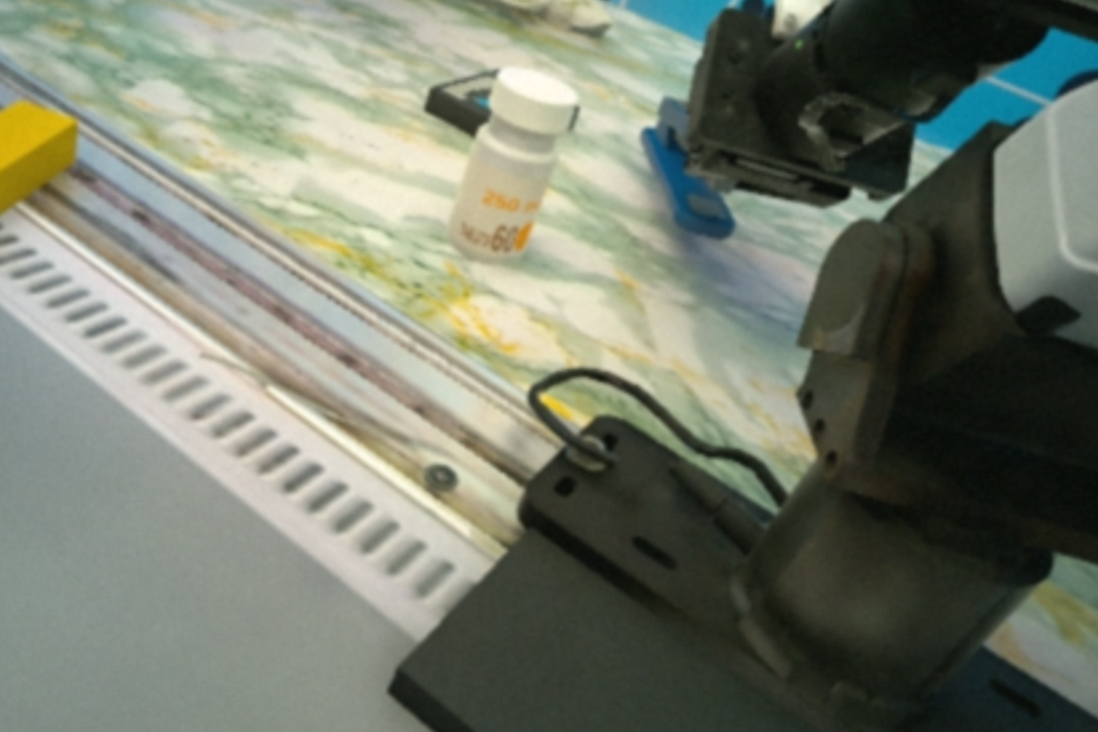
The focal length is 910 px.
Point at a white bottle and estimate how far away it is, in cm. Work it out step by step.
Pixel: (511, 188)
Opposite edges: (478, 261), (522, 128)
Span in the image = √((522 − 478)² + (261 − 128)²) = 140 px
Actual span ≈ 6.9 cm
Depth = focal length × actual span ÷ span in the image = 910 × 6.9 ÷ 140 = 44.9 cm
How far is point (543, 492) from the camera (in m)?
0.298
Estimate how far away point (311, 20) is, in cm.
69.1
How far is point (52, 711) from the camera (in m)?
0.218
